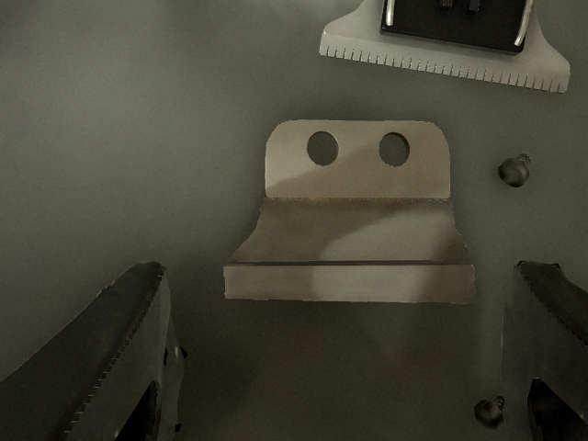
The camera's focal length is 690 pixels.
Q1. The tiny dark screw at pixel (515, 178): more than 150 millimeters from the lens or not?
A1. No.

Q2. Q: distance between the small flat metal plate at pixel (414, 211) and the spot at pixel (547, 299) (mm)?
A2. 29 millimeters.

Q3. Is the spot at pixel (107, 334) in excess of 30 millimeters from the lens?
A3. Yes.

Q4. Let me know the depth of the small flat metal plate at pixel (414, 211). In mm, please.
A4. 100 millimeters.

